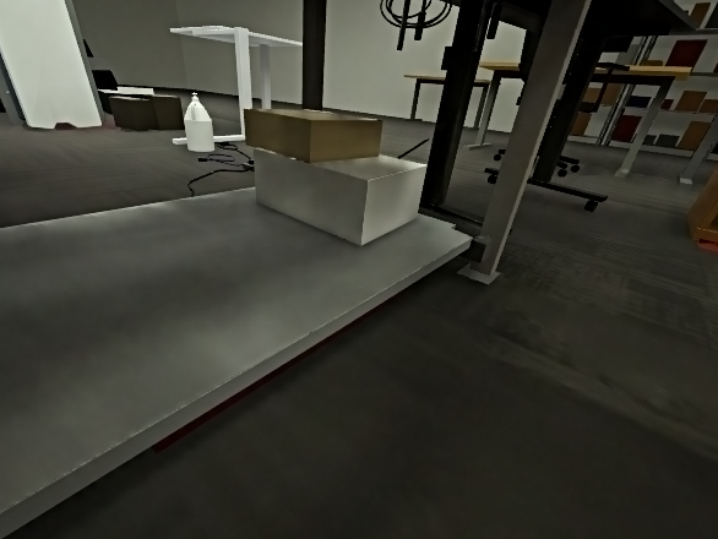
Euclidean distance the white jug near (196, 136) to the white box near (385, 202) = 1897 mm
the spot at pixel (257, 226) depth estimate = 810 mm
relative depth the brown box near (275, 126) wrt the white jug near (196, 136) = -1309 mm
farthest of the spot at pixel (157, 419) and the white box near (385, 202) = the white box near (385, 202)
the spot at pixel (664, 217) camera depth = 1795 mm
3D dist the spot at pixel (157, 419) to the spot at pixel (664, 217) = 2317 mm
